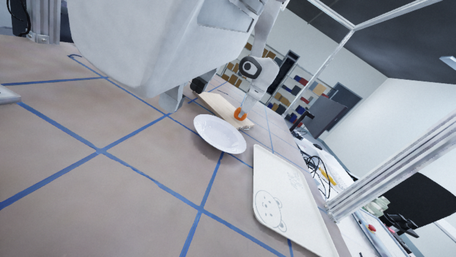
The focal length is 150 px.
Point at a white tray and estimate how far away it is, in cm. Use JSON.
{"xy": [282, 212], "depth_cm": 44.4}
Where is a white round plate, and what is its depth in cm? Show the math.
Position in the image: (214, 132)
Edge pixels: (195, 117), (244, 150)
Apparent span = sqrt((244 - 195)^2 + (150 - 117)^2) = 59 px
Physical span ≈ 21.4 cm
Depth = focal length * physical span / apparent span = 150 * 21.4 / 59 = 54.4 cm
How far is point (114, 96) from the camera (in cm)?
47.1
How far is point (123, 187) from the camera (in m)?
0.280
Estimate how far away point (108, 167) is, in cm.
29.5
